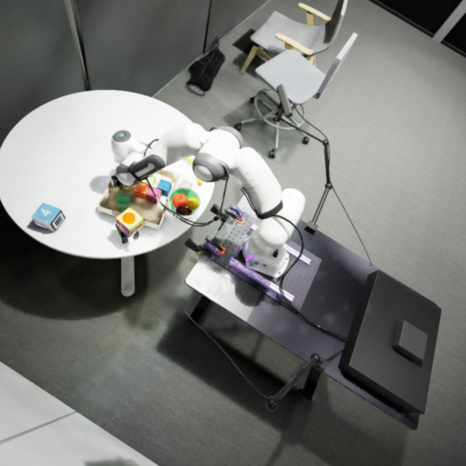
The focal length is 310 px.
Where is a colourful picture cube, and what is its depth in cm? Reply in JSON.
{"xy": [130, 227], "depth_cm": 125.2}
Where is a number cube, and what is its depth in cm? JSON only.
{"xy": [48, 213], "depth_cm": 127.3}
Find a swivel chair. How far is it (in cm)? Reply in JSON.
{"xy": [286, 62], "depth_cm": 250.9}
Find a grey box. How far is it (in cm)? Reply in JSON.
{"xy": [410, 335], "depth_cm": 131.7}
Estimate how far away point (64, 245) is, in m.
1.31
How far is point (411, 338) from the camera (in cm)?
131.2
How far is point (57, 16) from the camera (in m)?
1.55
